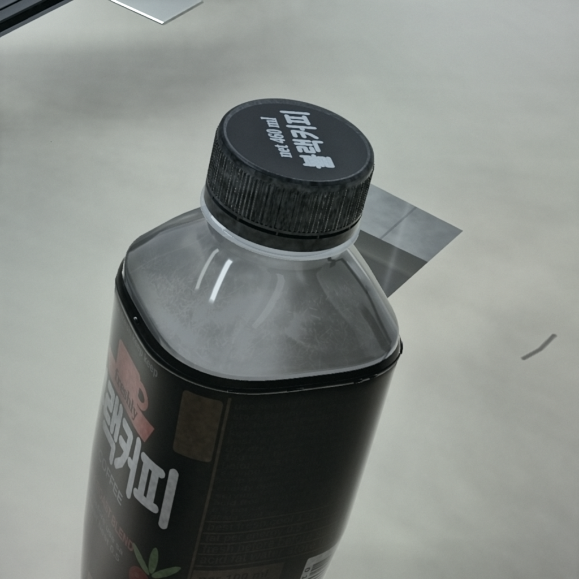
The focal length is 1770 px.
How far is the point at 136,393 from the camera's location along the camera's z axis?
44.4cm

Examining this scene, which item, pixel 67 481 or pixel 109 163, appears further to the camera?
pixel 109 163

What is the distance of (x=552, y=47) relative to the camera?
884 millimetres

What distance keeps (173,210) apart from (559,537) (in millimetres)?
208

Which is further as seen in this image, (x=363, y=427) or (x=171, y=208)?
(x=171, y=208)

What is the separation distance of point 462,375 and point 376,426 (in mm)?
191

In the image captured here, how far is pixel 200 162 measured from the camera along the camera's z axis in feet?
2.393

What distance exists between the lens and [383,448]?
60.3 centimetres

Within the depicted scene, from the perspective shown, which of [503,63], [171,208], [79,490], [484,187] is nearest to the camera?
[79,490]

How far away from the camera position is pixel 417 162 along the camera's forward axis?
76.5 centimetres

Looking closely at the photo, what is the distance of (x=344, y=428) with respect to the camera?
1.462 ft

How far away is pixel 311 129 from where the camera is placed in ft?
1.415

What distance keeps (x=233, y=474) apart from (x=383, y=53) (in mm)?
437

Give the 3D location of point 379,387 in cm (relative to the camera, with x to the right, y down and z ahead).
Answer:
(2.3, 2.4, 44.5)

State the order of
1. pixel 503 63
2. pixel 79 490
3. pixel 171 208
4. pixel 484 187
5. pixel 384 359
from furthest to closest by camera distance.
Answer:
1. pixel 503 63
2. pixel 484 187
3. pixel 171 208
4. pixel 79 490
5. pixel 384 359

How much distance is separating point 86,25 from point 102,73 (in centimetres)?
4.4

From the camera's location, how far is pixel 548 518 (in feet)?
1.936

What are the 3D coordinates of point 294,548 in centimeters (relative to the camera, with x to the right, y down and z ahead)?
(0.1, 6.8, 46.5)

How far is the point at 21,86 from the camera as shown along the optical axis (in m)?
0.750

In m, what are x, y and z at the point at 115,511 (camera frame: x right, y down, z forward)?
(-0.046, 0.058, 0.466)

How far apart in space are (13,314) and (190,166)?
131 millimetres

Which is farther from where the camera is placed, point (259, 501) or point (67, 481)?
point (67, 481)

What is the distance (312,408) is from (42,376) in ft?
0.606
